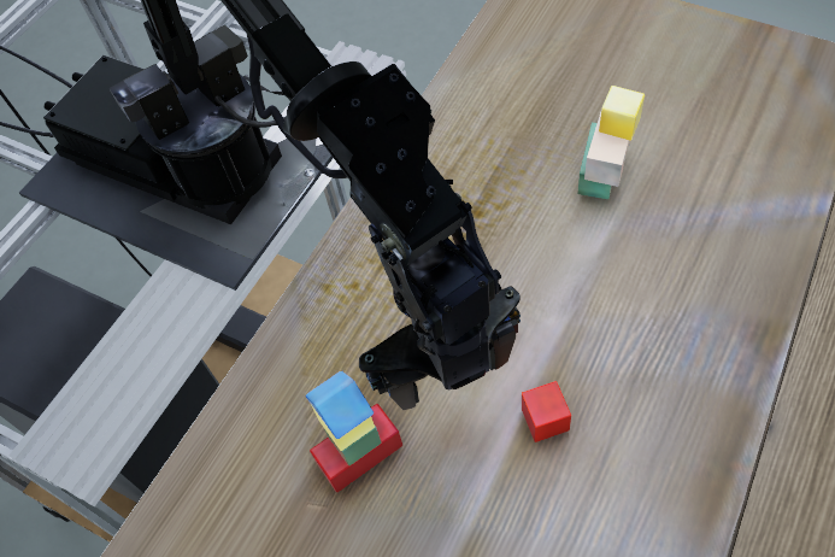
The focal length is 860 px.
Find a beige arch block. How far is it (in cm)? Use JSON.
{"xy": [607, 153], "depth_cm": 72.3}
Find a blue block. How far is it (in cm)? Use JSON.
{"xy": [348, 409], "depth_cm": 56.4}
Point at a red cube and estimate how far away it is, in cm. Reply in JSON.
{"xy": [542, 415], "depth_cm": 63.1}
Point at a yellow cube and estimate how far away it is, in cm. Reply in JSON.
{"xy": [622, 101], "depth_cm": 71.2}
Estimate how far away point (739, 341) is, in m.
0.688
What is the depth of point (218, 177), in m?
0.731
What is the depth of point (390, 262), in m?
0.406
